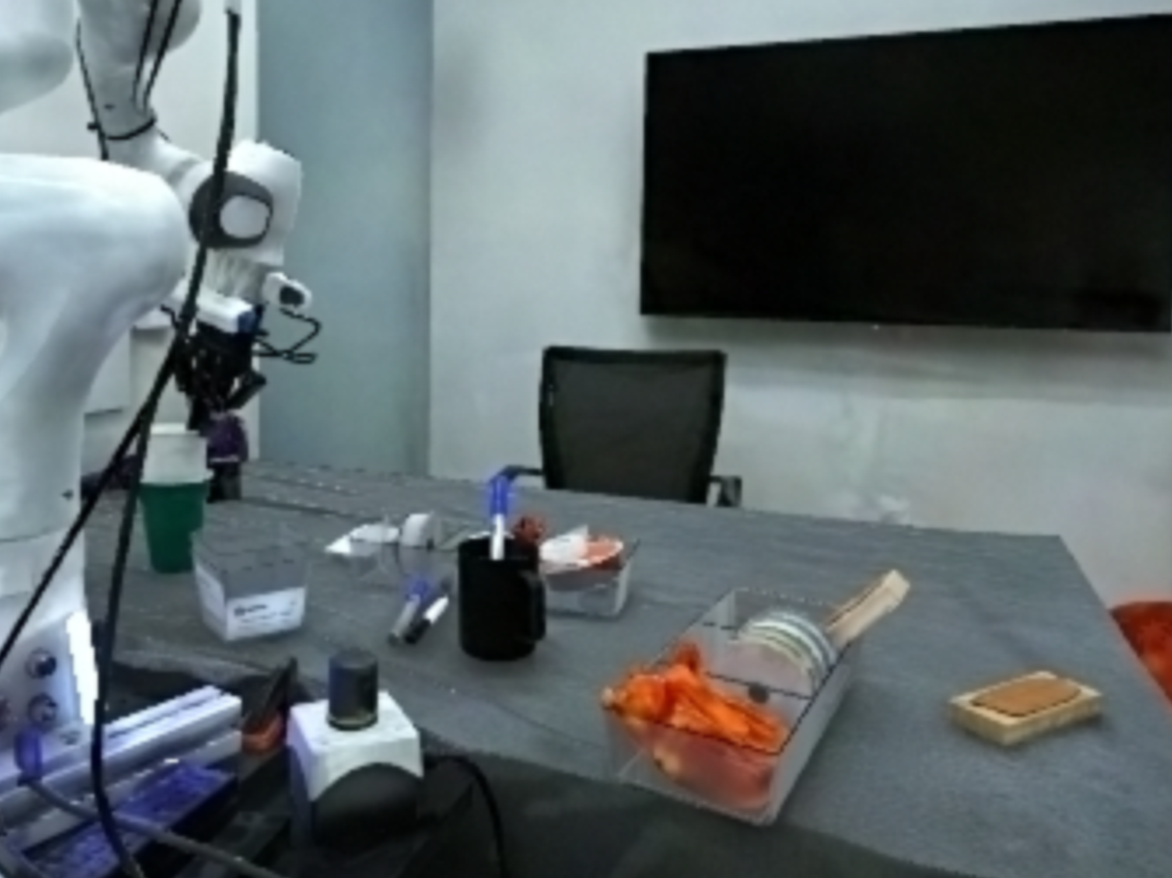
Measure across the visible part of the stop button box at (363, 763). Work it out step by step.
Physical span ~ 11.9 cm
Edge pixels: (335, 652), (380, 831)
Span in pixels = sqrt((380 - 335)**2 + (831 - 652)**2) = 185 px
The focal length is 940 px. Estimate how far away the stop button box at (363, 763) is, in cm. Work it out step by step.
Depth = focal length * physical span / span in pixels = 940 * 11.9 / 185 = 60.5 cm
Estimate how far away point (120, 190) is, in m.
0.617
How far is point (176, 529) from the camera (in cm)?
115.1
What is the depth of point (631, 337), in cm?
281.1
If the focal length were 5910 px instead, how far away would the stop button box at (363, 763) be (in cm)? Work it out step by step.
Depth = focal length * physical span / span in pixels = 5910 * 11.9 / 185 = 380.2 cm
